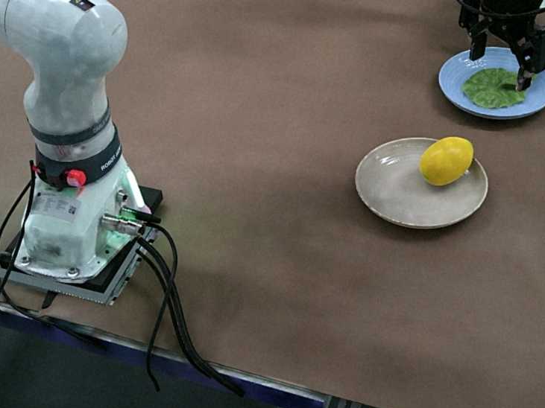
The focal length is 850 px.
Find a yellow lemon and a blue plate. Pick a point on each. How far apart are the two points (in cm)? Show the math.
Yellow lemon: at (441, 166), depth ≈ 127.9 cm
Blue plate: at (500, 56), depth ≈ 152.8 cm
Gap across the image ≈ 26.9 cm
Depth gap = 152.8 - 127.9 = 24.9 cm
Distance = sqrt(gap across the image^2 + depth gap^2) = sqrt(26.9^2 + 24.9^2) = 36.7 cm
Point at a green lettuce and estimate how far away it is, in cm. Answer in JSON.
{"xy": [493, 83], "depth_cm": 148.8}
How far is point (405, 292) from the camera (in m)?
1.186
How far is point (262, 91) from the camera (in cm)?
152.6
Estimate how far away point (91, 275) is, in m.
1.200
